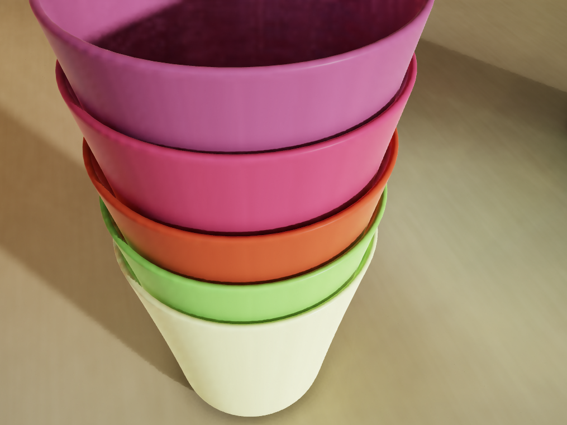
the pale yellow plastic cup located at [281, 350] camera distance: 14.0 centimeters
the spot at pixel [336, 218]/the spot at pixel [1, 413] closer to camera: The spot at pixel [336, 218]
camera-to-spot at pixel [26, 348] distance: 21.3 centimeters
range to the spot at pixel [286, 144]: 8.8 centimeters
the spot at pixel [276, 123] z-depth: 8.3 centimeters
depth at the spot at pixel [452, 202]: 28.0 centimeters
